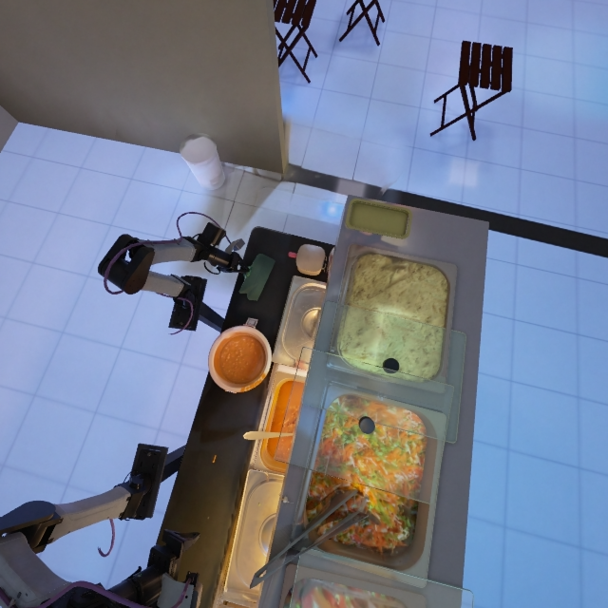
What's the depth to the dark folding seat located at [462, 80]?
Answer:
1890 mm
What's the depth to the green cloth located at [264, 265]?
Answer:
1159 mm
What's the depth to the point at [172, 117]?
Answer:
1937 mm
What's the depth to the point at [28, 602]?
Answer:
457 mm
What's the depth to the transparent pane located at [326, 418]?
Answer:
622 mm
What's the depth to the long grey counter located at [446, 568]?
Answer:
568 mm
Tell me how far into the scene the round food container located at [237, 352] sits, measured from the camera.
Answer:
1059 mm
